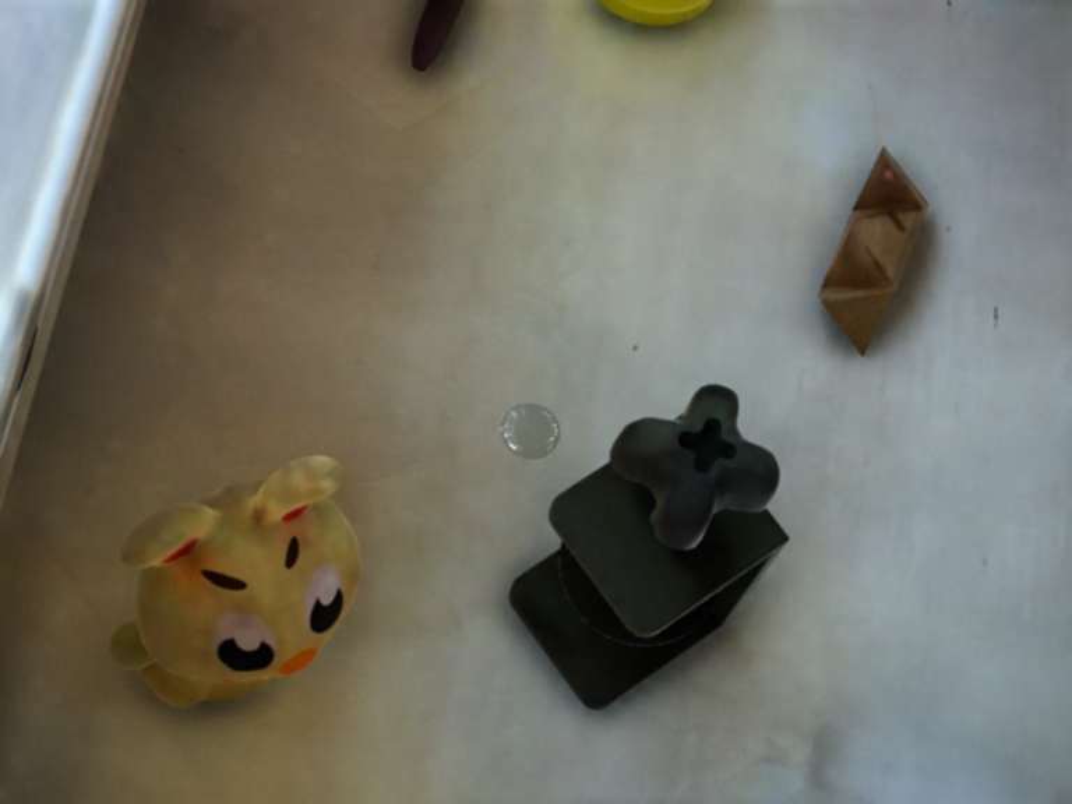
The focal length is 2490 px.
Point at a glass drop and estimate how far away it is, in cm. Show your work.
Pixel: (524, 427)
Edges: (508, 409), (551, 452)
Size in pixels = √((551 − 508)² + (452 − 409)²) = 61 px
Actual size ≈ 1.9 cm
Distance = focal length × actual size ÷ size in pixels = 2490 × 1.9 ÷ 61 = 77.6 cm
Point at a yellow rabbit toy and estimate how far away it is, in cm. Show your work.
Pixel: (256, 595)
Edges: (111, 635), (358, 544)
Size in pixels = √((358 − 111)² + (635 − 544)²) = 263 px
Actual size ≈ 7.3 cm
Distance = focal length × actual size ÷ size in pixels = 2490 × 7.3 ÷ 263 = 69.1 cm
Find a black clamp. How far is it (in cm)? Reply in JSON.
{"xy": [705, 497], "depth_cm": 63.0}
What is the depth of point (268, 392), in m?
0.76
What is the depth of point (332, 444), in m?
0.76
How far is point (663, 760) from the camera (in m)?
0.73
